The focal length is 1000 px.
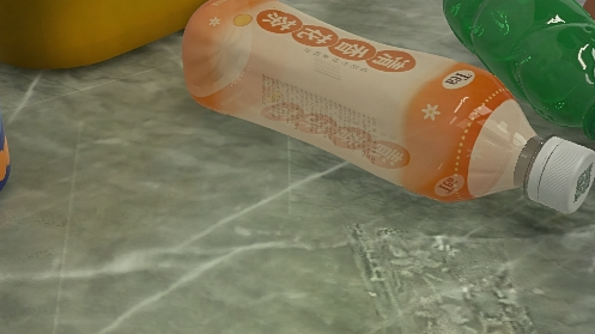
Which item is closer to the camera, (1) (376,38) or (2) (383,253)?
(2) (383,253)

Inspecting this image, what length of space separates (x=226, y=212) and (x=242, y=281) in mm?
52

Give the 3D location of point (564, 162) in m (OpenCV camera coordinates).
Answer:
(0.115, -0.002, 0.432)

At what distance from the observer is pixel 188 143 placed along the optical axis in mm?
525

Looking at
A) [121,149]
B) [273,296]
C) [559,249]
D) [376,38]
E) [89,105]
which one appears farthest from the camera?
[376,38]

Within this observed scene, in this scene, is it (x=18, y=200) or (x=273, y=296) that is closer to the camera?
(x=273, y=296)

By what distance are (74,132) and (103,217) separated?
0.267 feet

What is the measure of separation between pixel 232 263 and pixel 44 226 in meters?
0.092

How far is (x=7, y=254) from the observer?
44.6 cm

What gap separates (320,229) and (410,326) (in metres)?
0.074

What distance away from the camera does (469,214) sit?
1.552ft

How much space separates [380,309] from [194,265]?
84mm

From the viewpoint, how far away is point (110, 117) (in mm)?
546

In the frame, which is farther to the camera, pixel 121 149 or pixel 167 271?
pixel 121 149

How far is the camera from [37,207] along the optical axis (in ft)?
1.560

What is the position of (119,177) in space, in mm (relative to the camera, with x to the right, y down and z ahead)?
(-88, 5, 497)

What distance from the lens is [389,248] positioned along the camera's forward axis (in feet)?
1.480

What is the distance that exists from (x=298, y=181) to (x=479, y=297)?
0.116 meters

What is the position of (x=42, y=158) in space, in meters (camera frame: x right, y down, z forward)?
(-0.130, -0.004, 0.512)

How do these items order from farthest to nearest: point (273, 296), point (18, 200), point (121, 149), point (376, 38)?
point (376, 38), point (121, 149), point (18, 200), point (273, 296)

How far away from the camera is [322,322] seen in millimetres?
409

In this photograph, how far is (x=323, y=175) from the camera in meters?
0.500

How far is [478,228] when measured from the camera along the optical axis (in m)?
0.464
